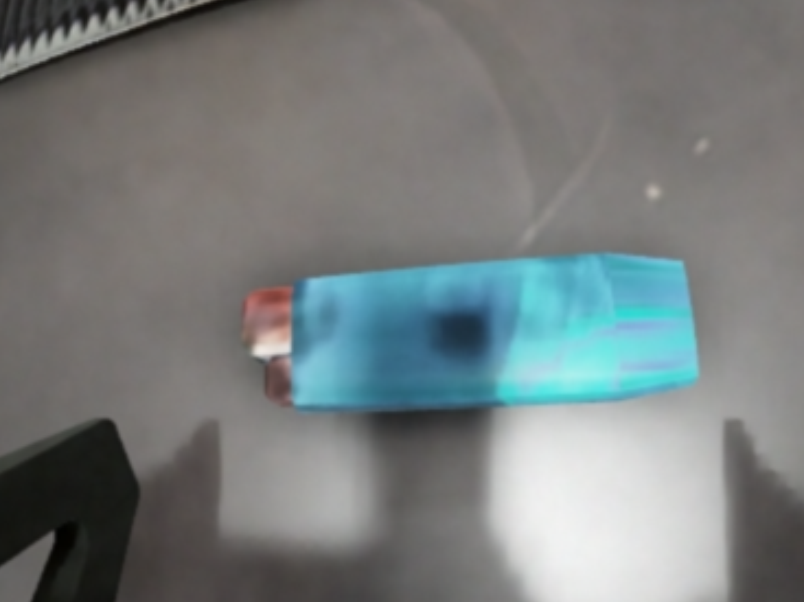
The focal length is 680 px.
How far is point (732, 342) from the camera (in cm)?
13.2
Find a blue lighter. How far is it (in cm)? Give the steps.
Pixel: (432, 322)
Endpoints: (240, 345), (691, 323)
Size in the image = sqrt((691 - 240)^2 + (345 - 323)^2) = 452 px
Physical size: about 8.4 cm
Depth = focal length * physical size / size in the image = 680 * 8.4 / 452 = 12.6 cm
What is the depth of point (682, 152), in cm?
13.9
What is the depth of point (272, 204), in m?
0.14
